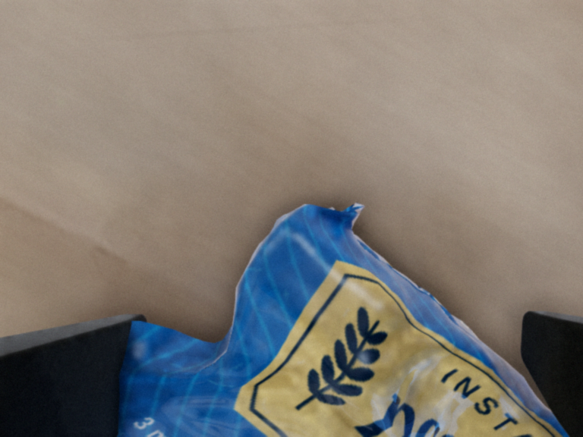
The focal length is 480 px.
Please tell me how far I should go up or down in the gripper frame to center on pixel (496, 39). In metres, please. -> up 0.069
Quick one: lateral offset from the jaws to pixel (13, 278) (metres)? -> left 0.077
Is pixel (496, 39) further left than the gripper is? Reply YES or NO. -> NO
